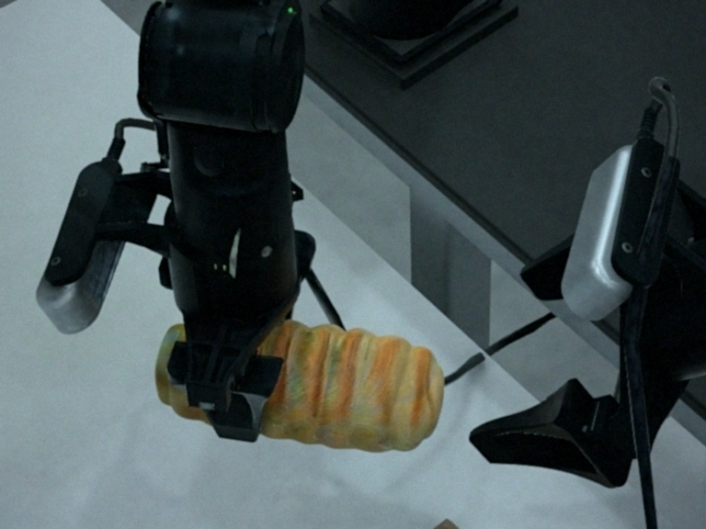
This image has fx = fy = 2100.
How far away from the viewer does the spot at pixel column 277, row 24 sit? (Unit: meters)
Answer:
0.91 m.
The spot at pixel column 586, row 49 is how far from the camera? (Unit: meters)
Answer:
1.36 m.
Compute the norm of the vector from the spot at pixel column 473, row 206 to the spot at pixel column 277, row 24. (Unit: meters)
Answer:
0.38 m.
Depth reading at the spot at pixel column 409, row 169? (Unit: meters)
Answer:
1.34 m.
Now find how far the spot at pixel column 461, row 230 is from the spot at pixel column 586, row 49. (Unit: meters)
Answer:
0.15 m.
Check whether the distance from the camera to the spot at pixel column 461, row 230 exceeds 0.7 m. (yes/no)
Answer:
Yes.
